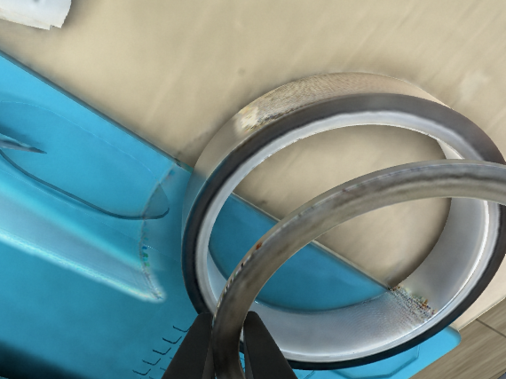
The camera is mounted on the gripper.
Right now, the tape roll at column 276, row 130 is 4.9 cm from the gripper tips.
